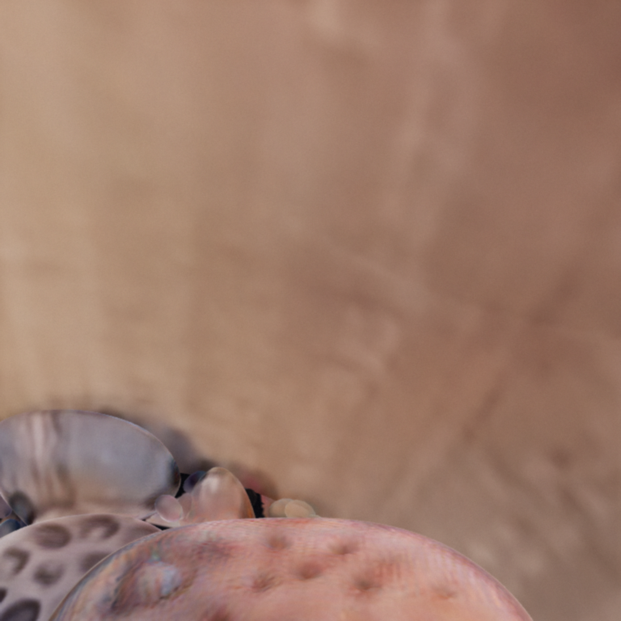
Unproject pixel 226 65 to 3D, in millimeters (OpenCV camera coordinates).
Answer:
(-25, -73, 189)

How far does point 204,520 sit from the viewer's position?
29.5cm

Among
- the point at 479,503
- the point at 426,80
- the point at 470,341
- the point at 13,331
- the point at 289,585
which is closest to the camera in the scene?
the point at 289,585

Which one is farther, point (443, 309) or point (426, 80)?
point (443, 309)

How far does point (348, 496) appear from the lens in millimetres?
295

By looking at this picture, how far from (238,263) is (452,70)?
0.384ft

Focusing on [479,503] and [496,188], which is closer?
[496,188]

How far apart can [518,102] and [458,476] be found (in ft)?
0.472

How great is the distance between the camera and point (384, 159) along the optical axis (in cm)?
18.5

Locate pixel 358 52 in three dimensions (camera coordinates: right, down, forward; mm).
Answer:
(13, -68, 165)

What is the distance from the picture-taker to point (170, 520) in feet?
0.934

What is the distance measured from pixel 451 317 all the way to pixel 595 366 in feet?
0.159

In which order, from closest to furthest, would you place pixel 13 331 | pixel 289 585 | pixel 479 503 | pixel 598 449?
pixel 289 585 < pixel 598 449 < pixel 479 503 < pixel 13 331

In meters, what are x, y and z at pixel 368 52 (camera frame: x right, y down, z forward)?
(0.015, -0.067, 0.164)

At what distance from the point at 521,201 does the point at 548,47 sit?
0.042 meters

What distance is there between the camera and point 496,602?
9.3 centimetres

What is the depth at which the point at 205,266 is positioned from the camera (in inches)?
9.84

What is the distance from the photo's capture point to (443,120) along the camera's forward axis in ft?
0.543

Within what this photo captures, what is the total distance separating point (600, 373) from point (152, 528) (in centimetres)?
19.4

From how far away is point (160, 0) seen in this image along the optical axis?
180mm

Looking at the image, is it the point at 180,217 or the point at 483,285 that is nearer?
the point at 483,285

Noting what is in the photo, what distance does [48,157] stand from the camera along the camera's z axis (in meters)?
0.230

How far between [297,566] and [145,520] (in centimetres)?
22.3
